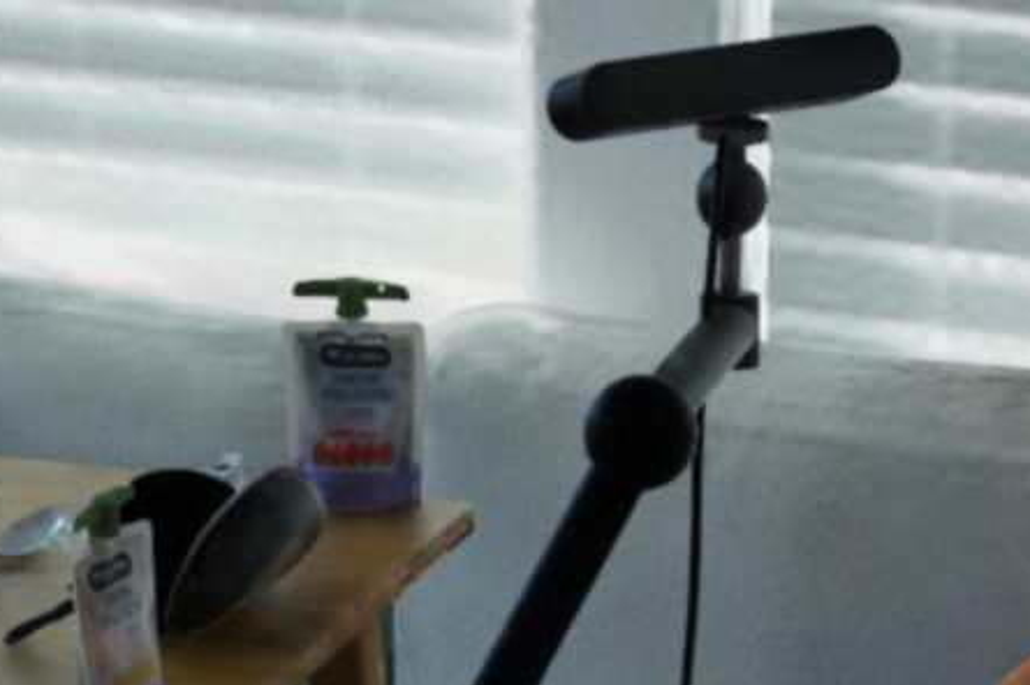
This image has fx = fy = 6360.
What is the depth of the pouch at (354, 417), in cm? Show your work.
True size: about 11.1 cm
Endpoints: (354, 317), (354, 516)
Apparent size = 516 - 317 = 199 px
Distance = focal length * true size / apparent size = 6360 * 11.1 / 199 = 354.8 cm
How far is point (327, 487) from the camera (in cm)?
353.1
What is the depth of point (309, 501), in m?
3.364
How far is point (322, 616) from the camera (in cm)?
337.2
